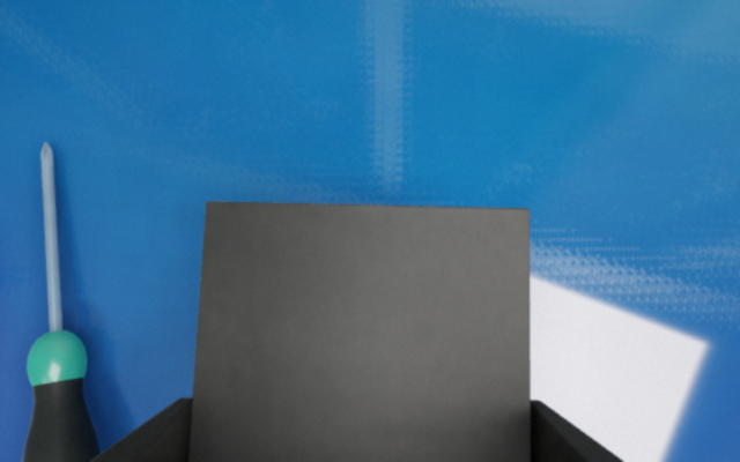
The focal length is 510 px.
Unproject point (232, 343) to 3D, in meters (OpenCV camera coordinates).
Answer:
(-0.029, 0.024, 0.108)

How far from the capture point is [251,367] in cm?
10.7

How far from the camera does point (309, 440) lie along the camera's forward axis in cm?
10.4

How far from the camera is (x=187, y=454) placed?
105 mm

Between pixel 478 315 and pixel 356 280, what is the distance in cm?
2.6

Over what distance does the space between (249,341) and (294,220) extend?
0.027 m

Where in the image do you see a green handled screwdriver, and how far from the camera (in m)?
(59, 382), 0.170 m

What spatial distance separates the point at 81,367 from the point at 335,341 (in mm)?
119

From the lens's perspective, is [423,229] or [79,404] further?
[79,404]

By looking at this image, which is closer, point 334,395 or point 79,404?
point 334,395

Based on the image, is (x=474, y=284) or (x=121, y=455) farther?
(x=474, y=284)

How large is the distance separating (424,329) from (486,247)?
0.021 meters

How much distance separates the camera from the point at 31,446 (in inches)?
6.40

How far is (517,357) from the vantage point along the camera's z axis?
0.104 metres

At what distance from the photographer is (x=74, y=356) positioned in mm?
175

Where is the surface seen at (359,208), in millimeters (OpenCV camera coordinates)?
(-2, -5, 109)

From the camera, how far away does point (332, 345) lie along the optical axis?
0.349 feet

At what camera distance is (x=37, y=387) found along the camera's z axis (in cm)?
16.9
